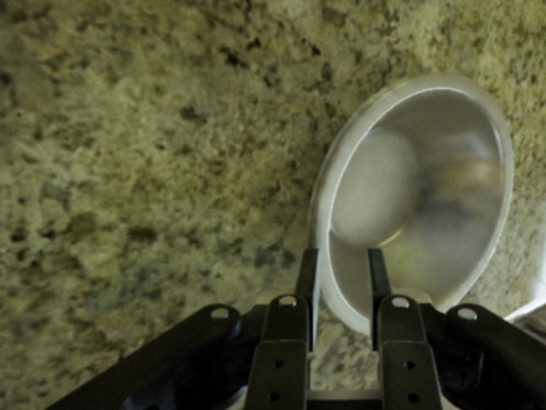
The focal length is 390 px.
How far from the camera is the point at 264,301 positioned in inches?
5.10

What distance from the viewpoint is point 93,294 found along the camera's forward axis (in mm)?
190

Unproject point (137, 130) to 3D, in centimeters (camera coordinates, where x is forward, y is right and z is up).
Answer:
(17.6, -5.4, 3.3)

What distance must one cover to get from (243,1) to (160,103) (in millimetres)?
59

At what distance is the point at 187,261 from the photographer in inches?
7.99

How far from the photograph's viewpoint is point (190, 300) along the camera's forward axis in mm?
210

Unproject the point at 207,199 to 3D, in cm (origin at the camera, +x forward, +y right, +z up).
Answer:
(19.8, -2.8, 0.4)

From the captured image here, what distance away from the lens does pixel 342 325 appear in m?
0.261

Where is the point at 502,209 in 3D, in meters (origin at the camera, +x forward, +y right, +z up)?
(0.218, 0.142, -0.002)

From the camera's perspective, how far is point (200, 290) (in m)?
0.211

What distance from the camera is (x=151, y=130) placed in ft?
0.585

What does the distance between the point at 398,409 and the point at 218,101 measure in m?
0.150

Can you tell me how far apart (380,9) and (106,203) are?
0.554ft

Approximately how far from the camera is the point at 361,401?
8.4cm

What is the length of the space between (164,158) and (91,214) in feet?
0.120

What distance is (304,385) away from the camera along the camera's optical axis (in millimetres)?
84
